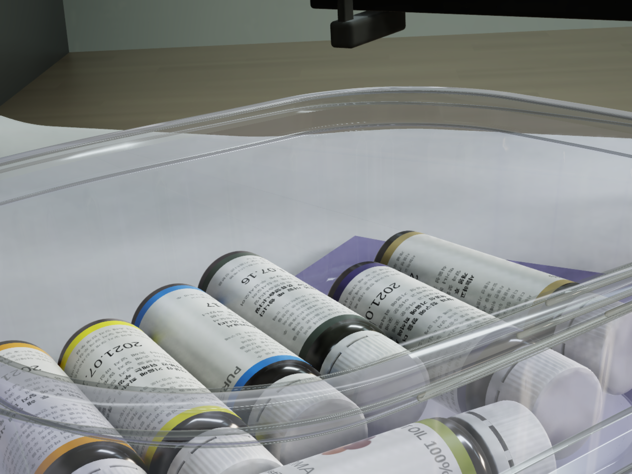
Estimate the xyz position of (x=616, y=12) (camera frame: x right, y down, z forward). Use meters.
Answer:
(0.186, -0.139, 0.718)

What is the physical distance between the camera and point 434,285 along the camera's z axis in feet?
0.987

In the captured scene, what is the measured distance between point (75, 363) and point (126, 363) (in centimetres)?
1.8

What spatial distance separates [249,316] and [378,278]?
34 mm

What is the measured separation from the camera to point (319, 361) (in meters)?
0.261

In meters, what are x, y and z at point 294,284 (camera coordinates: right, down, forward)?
(-0.005, 0.012, 0.289)

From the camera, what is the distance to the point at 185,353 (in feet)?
0.874

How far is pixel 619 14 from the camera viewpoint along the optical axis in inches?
28.25

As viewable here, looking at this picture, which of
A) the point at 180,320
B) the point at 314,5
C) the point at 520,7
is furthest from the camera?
the point at 314,5

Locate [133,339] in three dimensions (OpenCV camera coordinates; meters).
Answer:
(-0.041, 0.023, 0.263)

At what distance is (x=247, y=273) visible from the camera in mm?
299

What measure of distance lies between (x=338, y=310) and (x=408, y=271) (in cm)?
4.2

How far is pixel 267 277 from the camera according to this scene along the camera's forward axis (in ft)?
0.967

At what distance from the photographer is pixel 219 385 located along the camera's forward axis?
0.251 m

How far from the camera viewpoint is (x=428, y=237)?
317 millimetres

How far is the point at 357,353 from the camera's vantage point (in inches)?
10.01

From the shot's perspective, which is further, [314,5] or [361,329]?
[314,5]

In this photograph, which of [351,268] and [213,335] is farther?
[351,268]

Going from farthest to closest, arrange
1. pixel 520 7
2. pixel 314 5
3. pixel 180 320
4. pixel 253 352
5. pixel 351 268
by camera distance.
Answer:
pixel 314 5 > pixel 520 7 > pixel 351 268 > pixel 180 320 > pixel 253 352

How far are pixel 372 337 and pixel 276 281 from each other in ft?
0.133

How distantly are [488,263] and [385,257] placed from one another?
3.2 cm

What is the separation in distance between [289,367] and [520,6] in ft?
1.807

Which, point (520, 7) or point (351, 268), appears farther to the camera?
point (520, 7)
